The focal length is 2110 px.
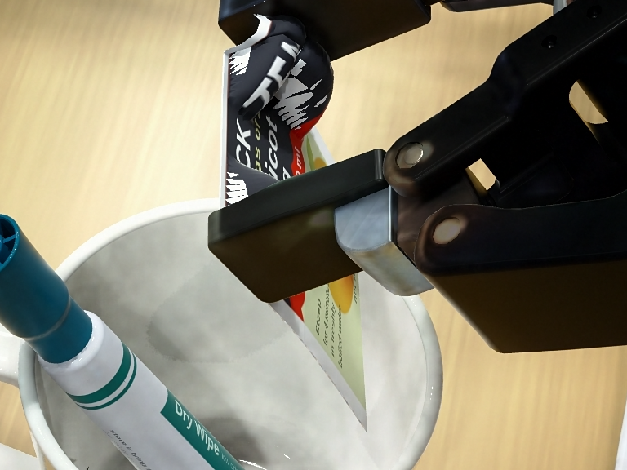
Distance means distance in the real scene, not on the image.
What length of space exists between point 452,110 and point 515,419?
0.229m

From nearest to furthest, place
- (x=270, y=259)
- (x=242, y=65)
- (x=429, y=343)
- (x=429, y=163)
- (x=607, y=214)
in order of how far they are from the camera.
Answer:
(x=607, y=214) < (x=429, y=163) < (x=270, y=259) < (x=242, y=65) < (x=429, y=343)

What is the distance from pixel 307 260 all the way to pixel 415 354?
10.8 centimetres

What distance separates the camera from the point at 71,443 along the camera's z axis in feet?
1.681

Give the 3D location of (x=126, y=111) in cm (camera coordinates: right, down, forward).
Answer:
(-5.6, -3.7, 63.6)

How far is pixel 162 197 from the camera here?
61.5 cm

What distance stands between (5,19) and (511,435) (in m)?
0.210

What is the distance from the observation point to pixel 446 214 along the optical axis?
0.348m

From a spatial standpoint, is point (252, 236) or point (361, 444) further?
point (361, 444)

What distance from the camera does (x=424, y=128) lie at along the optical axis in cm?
36.1

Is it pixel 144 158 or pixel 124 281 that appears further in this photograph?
pixel 144 158

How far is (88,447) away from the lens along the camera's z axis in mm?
526

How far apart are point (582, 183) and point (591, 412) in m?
0.222

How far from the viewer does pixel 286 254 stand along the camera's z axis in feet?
1.252

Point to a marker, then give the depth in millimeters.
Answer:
(104, 361), 464 millimeters

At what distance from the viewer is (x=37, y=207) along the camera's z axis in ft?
2.000

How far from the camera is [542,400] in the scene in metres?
0.580

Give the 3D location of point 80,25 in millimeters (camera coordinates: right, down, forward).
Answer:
(-72, -65, 657)
